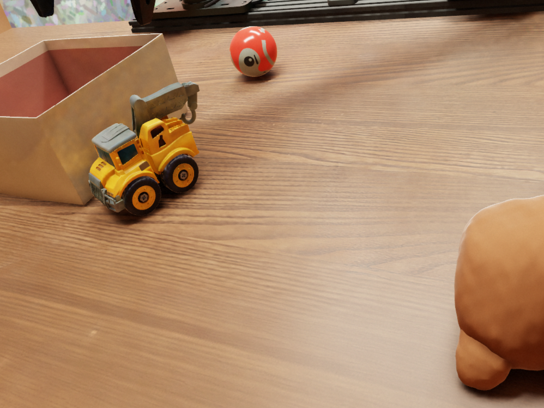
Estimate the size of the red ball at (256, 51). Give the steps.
True size ≈ 5.9 cm
Edge pixels: (229, 51), (277, 51)
Apparent size = 277 - 229 = 48 px
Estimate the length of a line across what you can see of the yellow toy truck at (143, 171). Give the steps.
True size ≈ 10.2 cm
Edge pixels: (143, 97), (143, 214)
Apparent size = 214 - 97 = 117 px
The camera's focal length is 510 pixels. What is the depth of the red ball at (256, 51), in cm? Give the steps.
Depth = focal length * true size / apparent size = 510 * 5.9 / 48 = 62.7 cm
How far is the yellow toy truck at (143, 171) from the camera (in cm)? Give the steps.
Depth = focal length * true size / apparent size = 510 * 10.2 / 117 = 44.5 cm
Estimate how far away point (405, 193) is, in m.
0.403
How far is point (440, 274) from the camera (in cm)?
33.1
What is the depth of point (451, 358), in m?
0.283
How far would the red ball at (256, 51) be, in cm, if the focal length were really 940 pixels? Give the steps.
Depth = focal length * true size / apparent size = 940 * 5.9 / 48 = 115.5 cm
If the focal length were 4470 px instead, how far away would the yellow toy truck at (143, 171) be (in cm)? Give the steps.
Depth = focal length * true size / apparent size = 4470 * 10.2 / 117 = 389.7 cm
